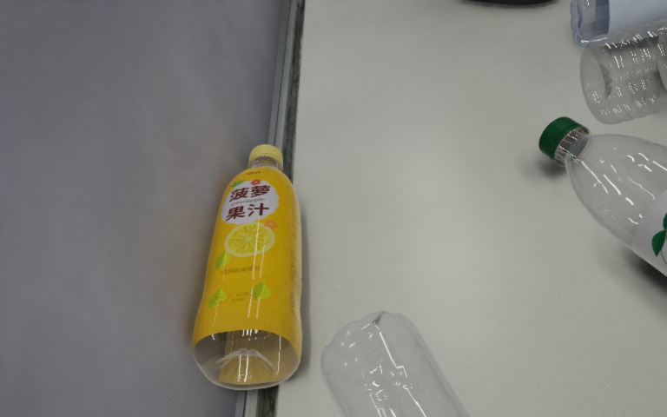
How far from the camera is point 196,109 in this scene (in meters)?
0.399

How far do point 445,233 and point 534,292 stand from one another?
0.080 meters

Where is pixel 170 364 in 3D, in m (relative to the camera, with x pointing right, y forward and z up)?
(-0.092, 0.297, -0.088)

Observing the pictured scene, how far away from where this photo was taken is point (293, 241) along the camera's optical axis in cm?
37.8

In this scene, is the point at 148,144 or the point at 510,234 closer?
the point at 148,144

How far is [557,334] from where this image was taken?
0.324 meters

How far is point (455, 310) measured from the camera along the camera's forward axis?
35.4 cm

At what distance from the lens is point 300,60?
0.662 meters

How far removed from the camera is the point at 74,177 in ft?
0.810

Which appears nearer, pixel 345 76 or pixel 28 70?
pixel 28 70

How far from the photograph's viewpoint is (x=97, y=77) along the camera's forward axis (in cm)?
28.0

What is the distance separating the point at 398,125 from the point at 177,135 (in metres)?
0.222

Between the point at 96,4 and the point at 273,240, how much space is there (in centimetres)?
17.6

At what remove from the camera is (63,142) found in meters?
0.244

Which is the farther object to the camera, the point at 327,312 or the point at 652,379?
the point at 327,312

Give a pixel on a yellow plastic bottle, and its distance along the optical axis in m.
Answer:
(247, 250), 0.352 m

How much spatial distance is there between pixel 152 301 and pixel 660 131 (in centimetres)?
38.9

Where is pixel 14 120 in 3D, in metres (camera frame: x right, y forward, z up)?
(-0.132, 0.217, 0.036)
